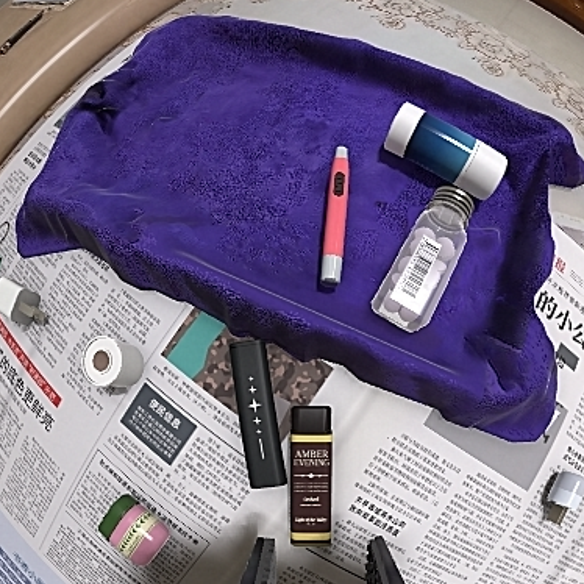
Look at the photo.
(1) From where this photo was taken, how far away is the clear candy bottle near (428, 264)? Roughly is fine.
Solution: ~17 cm
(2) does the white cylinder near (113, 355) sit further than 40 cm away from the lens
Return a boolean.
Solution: false
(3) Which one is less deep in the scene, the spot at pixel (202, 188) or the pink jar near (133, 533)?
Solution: the pink jar near (133, 533)
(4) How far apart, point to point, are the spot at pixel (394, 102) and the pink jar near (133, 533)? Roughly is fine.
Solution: ~34 cm
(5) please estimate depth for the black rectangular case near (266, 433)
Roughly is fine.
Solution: ~17 cm
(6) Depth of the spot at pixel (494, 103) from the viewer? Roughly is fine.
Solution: ~20 cm
